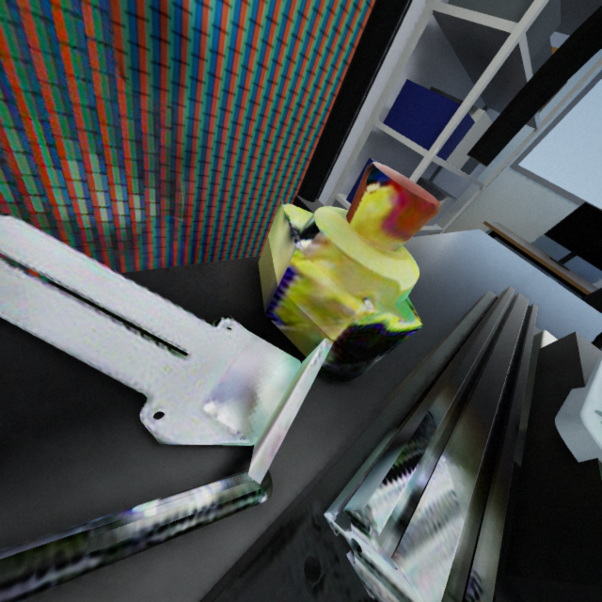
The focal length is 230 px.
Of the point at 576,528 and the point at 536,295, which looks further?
the point at 536,295

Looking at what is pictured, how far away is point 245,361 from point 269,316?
0.122 feet

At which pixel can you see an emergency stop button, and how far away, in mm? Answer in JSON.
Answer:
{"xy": [360, 291], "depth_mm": 106}

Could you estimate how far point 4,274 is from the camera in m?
0.097

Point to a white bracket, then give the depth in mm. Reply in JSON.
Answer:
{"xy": [251, 385], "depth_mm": 108}

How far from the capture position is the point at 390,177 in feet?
0.326

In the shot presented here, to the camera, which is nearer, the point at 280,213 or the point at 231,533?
the point at 231,533

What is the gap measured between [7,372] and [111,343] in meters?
0.030

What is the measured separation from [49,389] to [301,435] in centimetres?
9.9

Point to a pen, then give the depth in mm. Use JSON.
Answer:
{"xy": [48, 556], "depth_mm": 55}

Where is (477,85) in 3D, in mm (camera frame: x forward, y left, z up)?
(907, -694, 850)

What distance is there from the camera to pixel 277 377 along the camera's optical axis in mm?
116

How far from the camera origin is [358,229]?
0.377 ft

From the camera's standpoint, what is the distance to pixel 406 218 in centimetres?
10.3

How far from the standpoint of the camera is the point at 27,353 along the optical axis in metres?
0.087

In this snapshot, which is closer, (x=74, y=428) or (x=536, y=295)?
(x=74, y=428)

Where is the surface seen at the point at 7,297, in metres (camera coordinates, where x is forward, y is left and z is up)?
(0.092, 0.117, 0.001)

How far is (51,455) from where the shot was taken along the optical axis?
0.073 metres

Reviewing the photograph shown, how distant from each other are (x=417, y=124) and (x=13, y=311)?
1510mm

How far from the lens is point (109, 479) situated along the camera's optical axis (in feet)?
0.244
